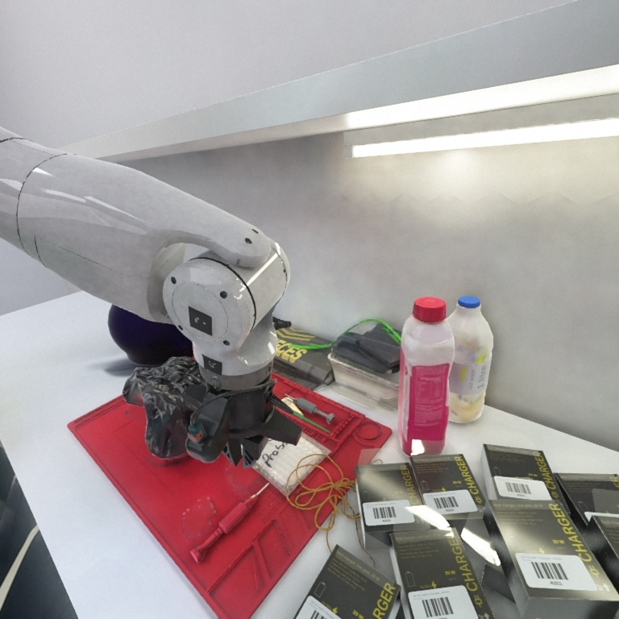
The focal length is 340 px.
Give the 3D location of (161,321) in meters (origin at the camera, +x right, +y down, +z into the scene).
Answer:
(-0.132, 0.010, 0.302)

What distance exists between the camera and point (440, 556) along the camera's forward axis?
0.35 metres

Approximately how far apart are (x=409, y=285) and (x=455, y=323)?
12.2 cm

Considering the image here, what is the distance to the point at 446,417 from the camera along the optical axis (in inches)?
18.27

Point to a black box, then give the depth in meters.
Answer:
(384, 491), 0.421 meters

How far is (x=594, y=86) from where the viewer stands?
0.904 feet

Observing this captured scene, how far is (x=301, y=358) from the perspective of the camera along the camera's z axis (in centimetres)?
71.7

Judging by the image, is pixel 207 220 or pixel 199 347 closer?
pixel 207 220

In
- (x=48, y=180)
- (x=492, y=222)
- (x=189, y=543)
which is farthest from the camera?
(x=492, y=222)

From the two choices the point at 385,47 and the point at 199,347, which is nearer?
the point at 199,347

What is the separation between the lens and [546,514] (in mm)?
345

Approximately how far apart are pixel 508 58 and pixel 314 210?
1.554 ft

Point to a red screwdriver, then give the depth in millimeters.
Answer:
[197, 552], 387 millimeters

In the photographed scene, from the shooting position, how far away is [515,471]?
42.9 cm

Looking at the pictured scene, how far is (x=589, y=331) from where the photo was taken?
1.480ft

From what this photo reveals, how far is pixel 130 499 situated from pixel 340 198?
0.58m

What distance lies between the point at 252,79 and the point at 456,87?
54.5cm

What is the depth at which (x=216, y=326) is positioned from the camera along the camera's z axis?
0.26 metres

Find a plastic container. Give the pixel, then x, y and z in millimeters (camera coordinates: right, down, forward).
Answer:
[359, 382], at (92, 136, 628)

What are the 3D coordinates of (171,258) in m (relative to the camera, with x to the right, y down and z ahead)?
(-0.122, -0.045, 0.298)
